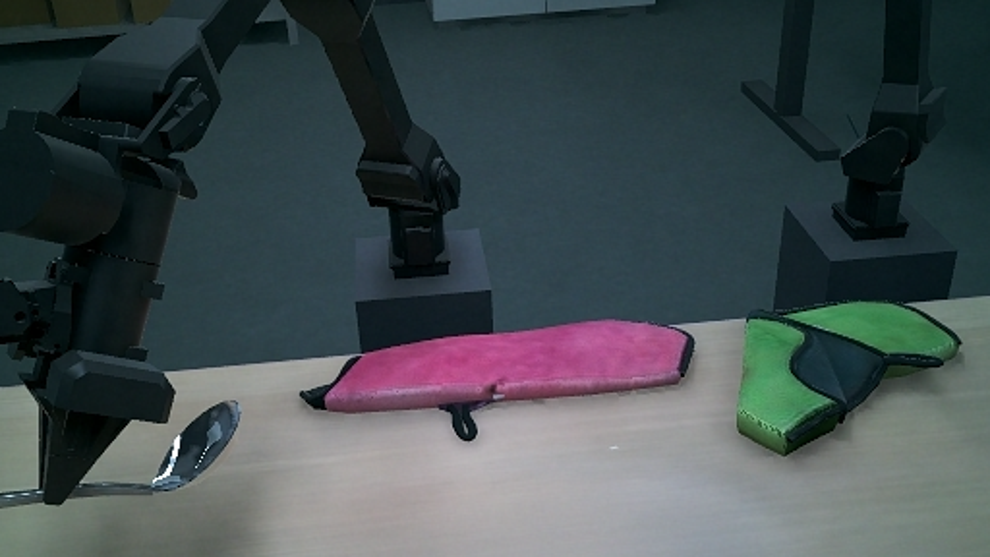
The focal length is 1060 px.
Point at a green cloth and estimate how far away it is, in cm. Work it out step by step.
Pixel: (807, 345)
Opposite edges: (740, 385), (941, 366)
Size in the image = sqrt((941 - 740)^2 + (385 - 366)^2) = 202 px
True size ≈ 17.6 cm
Depth = focal length * true size / size in the image = 1060 * 17.6 / 202 = 92.4 cm
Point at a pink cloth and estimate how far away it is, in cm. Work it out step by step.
Pixel: (642, 360)
Opposite edges: (309, 405), (690, 363)
Size in the image = sqrt((690 - 309)^2 + (405 - 363)^2) = 383 px
True size ≈ 33.3 cm
Depth = focal length * true size / size in the image = 1060 * 33.3 / 383 = 92.2 cm
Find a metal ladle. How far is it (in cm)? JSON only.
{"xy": [215, 445], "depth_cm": 71.4}
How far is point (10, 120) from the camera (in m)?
0.57
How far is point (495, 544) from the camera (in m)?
0.77
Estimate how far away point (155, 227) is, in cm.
64.4
